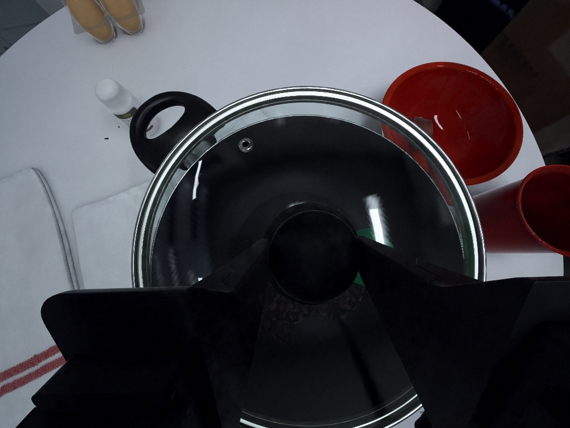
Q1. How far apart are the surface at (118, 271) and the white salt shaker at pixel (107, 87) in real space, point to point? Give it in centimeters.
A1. The distance is about 22.2 centimeters.

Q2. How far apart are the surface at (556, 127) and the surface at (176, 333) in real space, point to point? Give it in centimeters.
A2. The distance is about 67.0 centimeters.

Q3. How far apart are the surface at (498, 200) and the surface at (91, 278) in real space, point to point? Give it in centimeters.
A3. The distance is about 48.1 centimeters.

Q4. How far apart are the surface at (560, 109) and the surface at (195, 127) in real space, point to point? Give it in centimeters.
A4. The distance is about 63.3 centimeters.

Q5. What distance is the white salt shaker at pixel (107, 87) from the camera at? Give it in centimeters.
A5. 24.0 centimeters, roughly.

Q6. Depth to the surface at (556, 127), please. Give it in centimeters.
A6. Approximately 38.9 centimeters.

